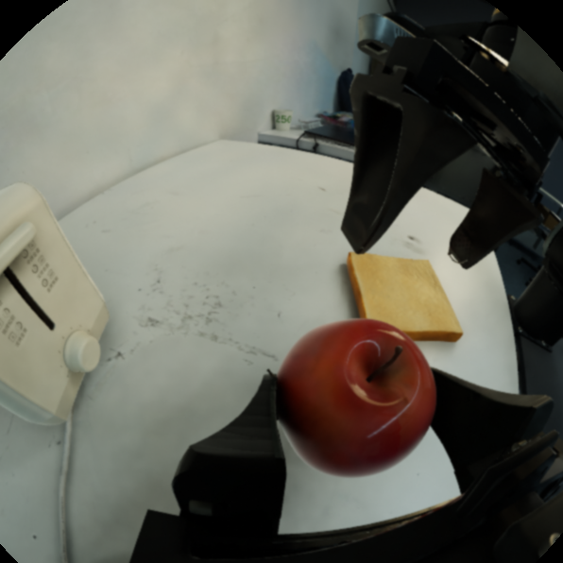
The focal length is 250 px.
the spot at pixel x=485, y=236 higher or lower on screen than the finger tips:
higher
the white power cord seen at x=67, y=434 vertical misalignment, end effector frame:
70 mm down
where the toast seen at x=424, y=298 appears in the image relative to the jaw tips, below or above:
above
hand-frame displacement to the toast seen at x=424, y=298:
124 mm right, 14 mm up, 128 mm forward
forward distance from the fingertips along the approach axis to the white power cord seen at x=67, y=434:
12 mm
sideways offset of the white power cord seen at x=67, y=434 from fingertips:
212 mm left
